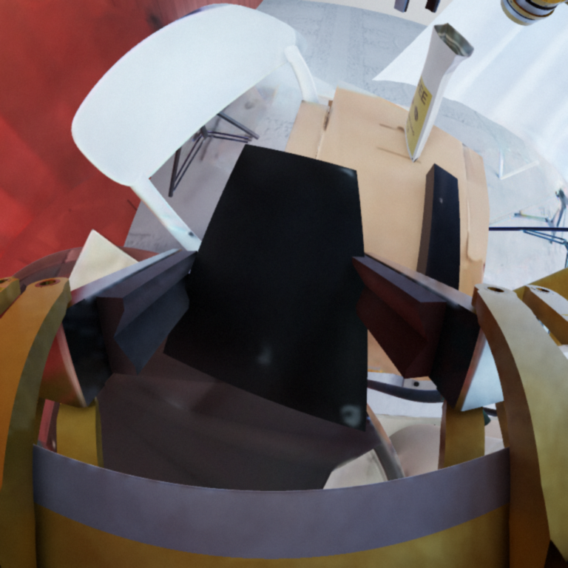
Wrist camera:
From the camera's perspective on the wrist, up or down to point at the white chair @ (x=177, y=105)? Tell me briefly.
Answer:
Go up to aim at the white chair @ (x=177, y=105).
From the camera's perspective on the wrist, up or down to point at the open pouch @ (x=420, y=116)? Tell me briefly.
Answer:
Go up to aim at the open pouch @ (x=420, y=116).
The open pouch @ (x=420, y=116) right of the gripper?
Answer:
yes
If we only count the gripper's forward direction, how far is the white chair @ (x=177, y=105) from the fingertips? (in inches) Tell me briefly.
Answer:
The white chair @ (x=177, y=105) is 9.1 in ahead.
Looking at the image, does the white chair @ (x=177, y=105) sit to the right of the end effector?
Answer:
no
If the gripper moves 20 in in the direction it points, is it still short of the open pouch @ (x=420, y=116), or not?
Answer:
no
